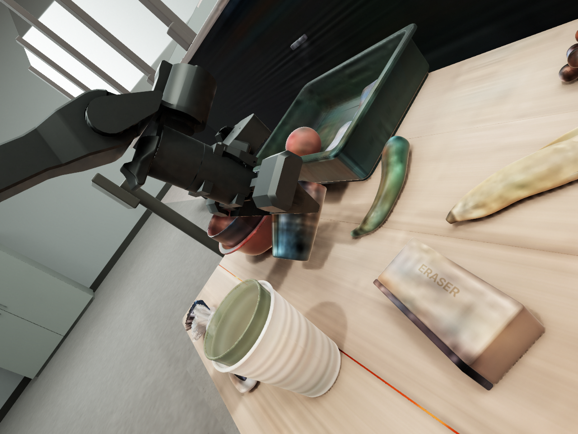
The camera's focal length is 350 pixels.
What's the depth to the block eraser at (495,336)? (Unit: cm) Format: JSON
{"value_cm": 22.7}

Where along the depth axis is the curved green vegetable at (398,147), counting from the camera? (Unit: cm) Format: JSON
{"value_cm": 46.0}

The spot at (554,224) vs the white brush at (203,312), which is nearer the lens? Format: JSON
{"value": "spot at (554,224)"}

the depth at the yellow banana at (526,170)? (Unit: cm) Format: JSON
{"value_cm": 29.0}

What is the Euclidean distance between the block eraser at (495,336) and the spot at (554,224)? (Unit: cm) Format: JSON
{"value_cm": 11.5}

